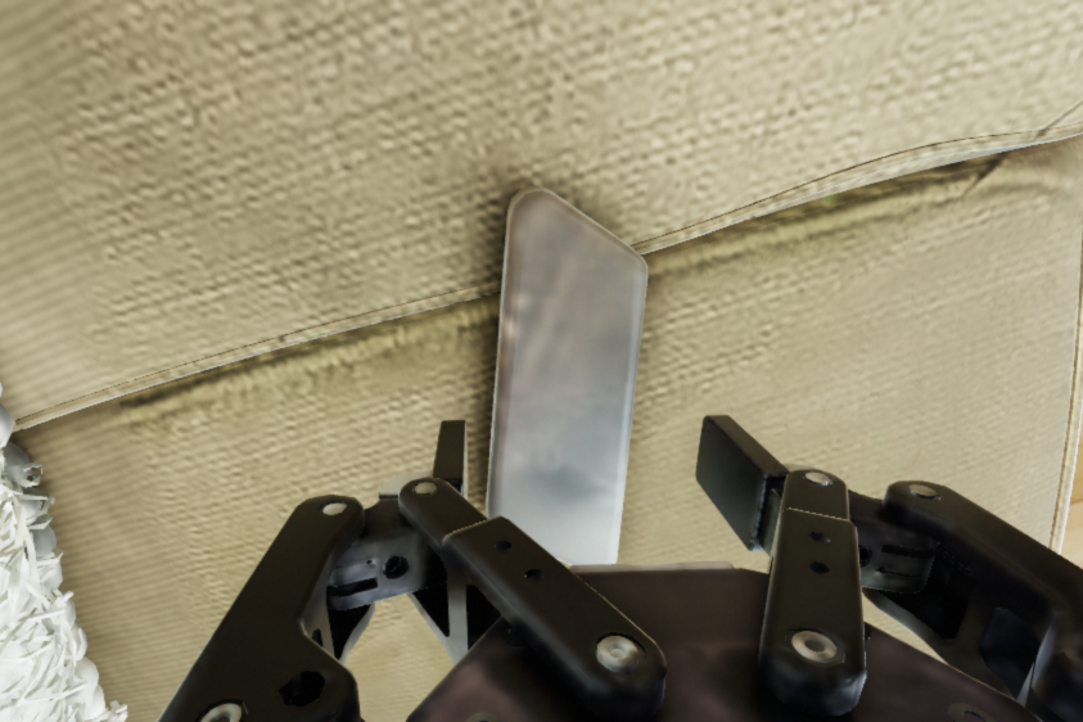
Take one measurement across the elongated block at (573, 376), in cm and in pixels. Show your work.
Real span ≈ 4.4 cm
Endpoints: (496, 370), (635, 381)
Span in pixels = sqrt((635 - 496)^2 + (381 - 370)^2) = 139 px
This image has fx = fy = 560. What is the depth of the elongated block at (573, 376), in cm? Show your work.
Distance from the camera = focal length * real span / span in pixels = 560 * 4.4 / 139 = 17.7 cm
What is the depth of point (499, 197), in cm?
16.7
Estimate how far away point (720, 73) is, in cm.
15.4
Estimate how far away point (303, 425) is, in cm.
19.9
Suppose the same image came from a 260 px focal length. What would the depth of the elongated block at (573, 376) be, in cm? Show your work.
Distance from the camera = focal length * real span / span in pixels = 260 * 4.4 / 139 = 8.2 cm
